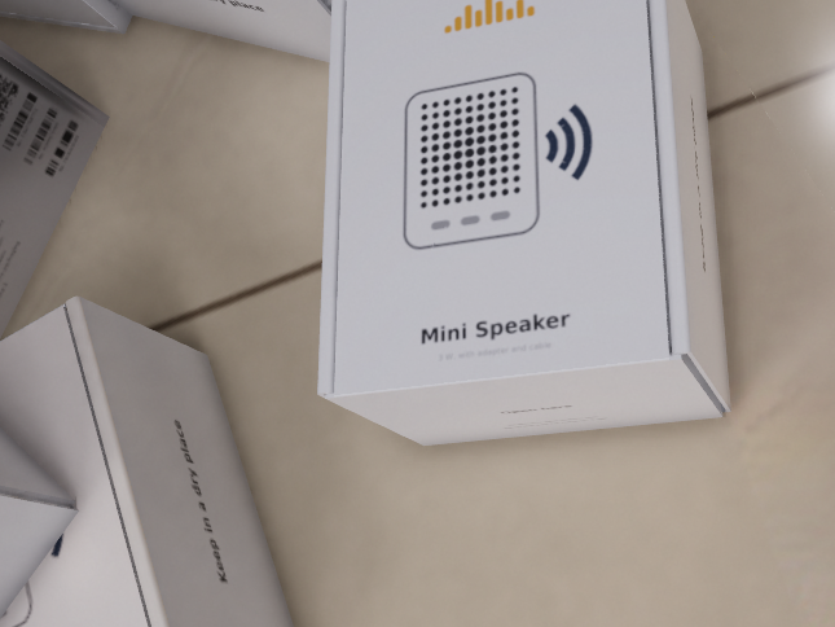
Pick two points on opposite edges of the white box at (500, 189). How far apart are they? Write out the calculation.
Actual size ≈ 14.3 cm
Endpoints: (325, 204), (711, 172)
Size in the image = √((711 − 325)² + (204 − 172)²) = 387 px
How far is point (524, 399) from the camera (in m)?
0.388
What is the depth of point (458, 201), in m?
0.385
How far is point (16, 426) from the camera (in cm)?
41.4
